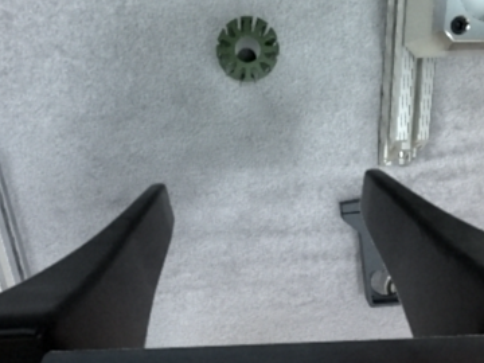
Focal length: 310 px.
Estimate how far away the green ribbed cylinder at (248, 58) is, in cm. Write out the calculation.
Real size ≈ 4.2 cm
Endpoints: (248, 16), (248, 85)
Apparent size = 85 - 16 = 69 px
Depth = focal length * real size / apparent size = 310 * 4.2 / 69 = 18.9 cm
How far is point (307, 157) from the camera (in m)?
0.249
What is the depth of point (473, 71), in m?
0.237
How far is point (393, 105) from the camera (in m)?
0.222
